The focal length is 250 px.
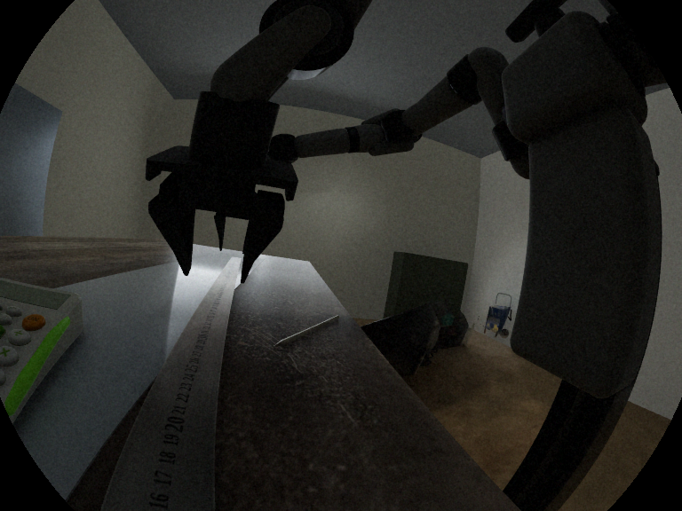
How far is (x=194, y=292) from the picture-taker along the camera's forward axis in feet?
0.954

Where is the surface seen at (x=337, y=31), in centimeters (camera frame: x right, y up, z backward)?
(-0.2, 13.1, -10.8)

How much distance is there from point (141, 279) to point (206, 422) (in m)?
0.309

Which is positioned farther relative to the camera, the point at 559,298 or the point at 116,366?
the point at 559,298

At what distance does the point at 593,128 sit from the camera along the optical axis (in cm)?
14.1

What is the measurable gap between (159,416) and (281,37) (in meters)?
0.188

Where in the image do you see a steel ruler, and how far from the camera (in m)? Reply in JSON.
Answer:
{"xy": [178, 436], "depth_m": 0.066}

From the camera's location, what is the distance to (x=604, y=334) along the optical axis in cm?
12.6

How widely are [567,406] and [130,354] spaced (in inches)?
19.43

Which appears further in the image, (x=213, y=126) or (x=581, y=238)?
(x=581, y=238)

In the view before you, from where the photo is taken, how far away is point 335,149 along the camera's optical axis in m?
0.537

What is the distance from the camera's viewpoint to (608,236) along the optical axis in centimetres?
13.5

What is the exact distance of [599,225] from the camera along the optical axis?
0.479 feet

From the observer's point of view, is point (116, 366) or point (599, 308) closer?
point (116, 366)

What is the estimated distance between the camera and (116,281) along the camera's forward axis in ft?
0.778

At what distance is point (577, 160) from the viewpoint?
17.0 centimetres

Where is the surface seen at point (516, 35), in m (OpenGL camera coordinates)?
(0.303, 0.381, -0.244)

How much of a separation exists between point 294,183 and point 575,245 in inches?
10.44
